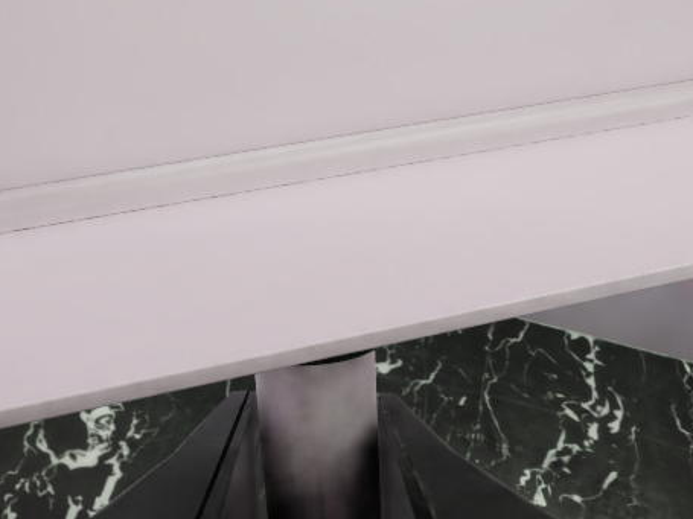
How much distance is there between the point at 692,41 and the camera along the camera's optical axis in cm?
8.8

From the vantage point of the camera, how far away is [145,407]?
574mm

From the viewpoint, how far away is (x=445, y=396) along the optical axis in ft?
2.032

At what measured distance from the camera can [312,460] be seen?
0.412 ft

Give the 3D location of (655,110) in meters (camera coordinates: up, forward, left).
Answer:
(0.015, 0.087, -0.031)

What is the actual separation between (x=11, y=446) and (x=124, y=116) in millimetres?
525

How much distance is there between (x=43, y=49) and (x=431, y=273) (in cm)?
4.1

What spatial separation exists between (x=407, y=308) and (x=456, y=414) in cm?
58.1

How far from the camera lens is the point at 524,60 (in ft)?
0.274

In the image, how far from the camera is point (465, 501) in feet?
0.300

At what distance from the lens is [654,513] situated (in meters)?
0.584

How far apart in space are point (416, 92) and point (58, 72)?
3.2cm

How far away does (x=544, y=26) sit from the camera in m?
0.084

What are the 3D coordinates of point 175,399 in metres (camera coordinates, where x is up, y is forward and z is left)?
(-0.099, 0.581, 0.120)

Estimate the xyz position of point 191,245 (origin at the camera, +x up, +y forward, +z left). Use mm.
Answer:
(1, 61, 11)

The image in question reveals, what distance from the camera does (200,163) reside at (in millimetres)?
76
